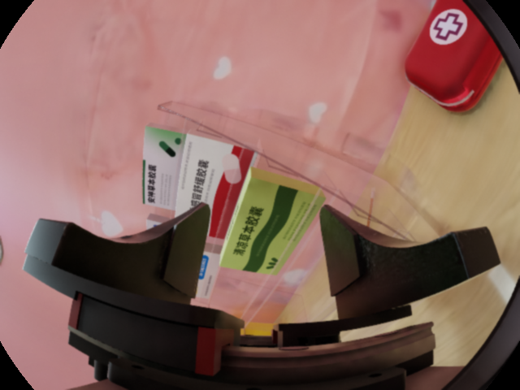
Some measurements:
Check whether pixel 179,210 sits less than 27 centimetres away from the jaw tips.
Yes.

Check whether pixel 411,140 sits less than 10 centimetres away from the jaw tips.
No.

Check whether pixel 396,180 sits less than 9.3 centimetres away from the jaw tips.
No.

